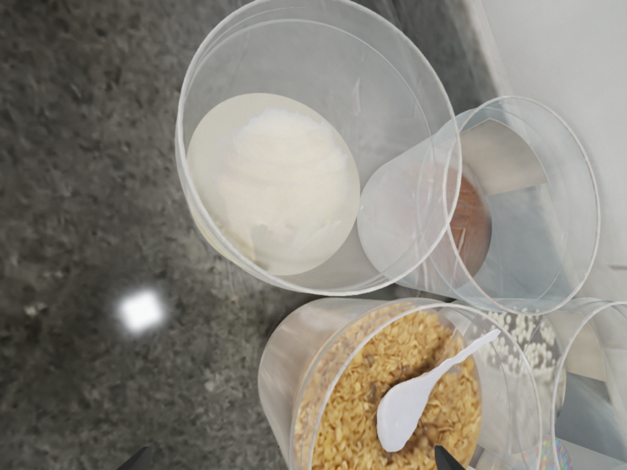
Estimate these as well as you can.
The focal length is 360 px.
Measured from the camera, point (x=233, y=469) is 13 inches away.
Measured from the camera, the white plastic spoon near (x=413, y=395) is 10 inches away.
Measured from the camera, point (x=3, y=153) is 11 inches away.
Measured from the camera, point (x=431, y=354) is 11 inches away.
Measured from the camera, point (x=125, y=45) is 13 inches away.
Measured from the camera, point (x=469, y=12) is 14 inches away.
